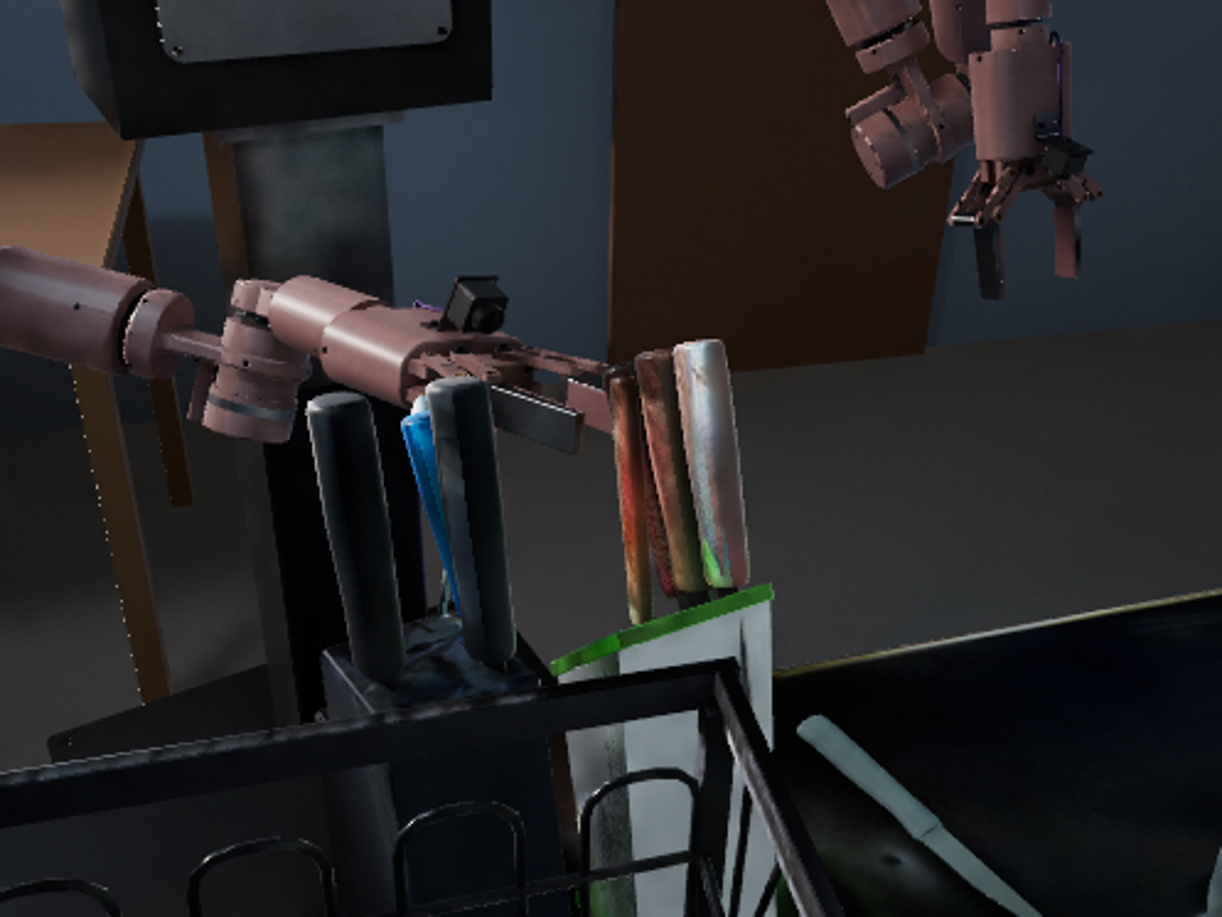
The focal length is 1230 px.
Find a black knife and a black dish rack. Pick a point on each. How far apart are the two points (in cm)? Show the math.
Black knife: pixel (478, 561), depth ≈ 46.1 cm
Black dish rack: pixel (168, 770), depth ≈ 31.4 cm
Offset in the image plane ≈ 5.9 cm
Depth offset = 46.1 - 31.4 = 14.7 cm
Straight-line distance = √(offset in the image plane² + depth offset²) = √(5.9² + 14.7²) = 15.8 cm
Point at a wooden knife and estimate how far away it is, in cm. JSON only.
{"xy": [635, 549], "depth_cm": 54.5}
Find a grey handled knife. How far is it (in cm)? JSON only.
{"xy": [881, 780], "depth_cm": 68.9}
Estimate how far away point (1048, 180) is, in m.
0.965
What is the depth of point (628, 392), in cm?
54.9
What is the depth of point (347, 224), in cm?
103.7
